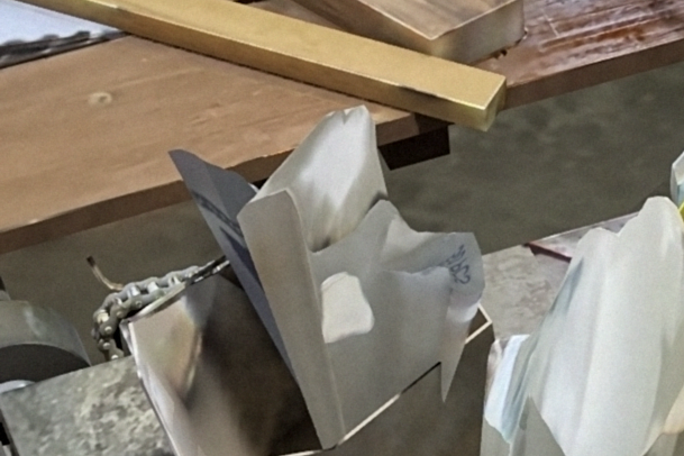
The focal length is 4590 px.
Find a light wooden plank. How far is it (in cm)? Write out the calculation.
Position in the image: (151, 15)
Opposite edges: (241, 63), (256, 7)
Apparent size = √((256 - 241)² + (63 - 7)²) = 58 px
Actual size ≈ 3.7 cm
Distance = focal length × actual size / apparent size = 4590 × 3.7 / 58 = 292.8 cm
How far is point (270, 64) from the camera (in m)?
2.818
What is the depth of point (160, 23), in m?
2.840
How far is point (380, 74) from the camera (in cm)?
278.6
